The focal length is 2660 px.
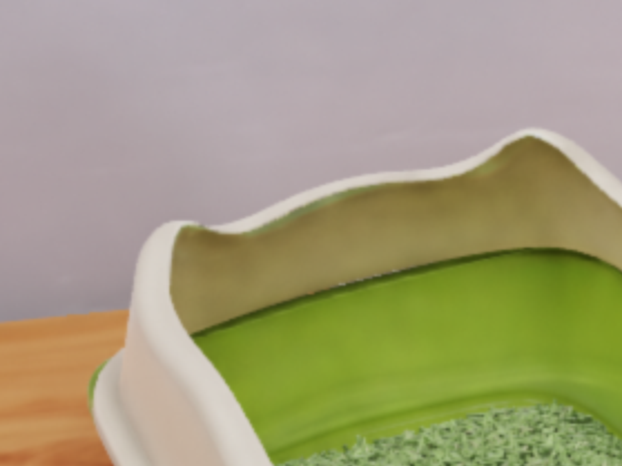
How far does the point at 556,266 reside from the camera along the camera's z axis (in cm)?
130.7

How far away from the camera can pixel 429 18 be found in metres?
1.384

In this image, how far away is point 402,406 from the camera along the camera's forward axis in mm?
1315

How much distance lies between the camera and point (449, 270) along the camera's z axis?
1.292 metres

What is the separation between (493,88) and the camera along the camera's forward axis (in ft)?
4.614

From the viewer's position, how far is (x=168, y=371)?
1.118 m

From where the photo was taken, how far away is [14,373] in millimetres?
1398

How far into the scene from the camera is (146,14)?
4.496 feet

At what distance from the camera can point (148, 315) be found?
1.153 meters
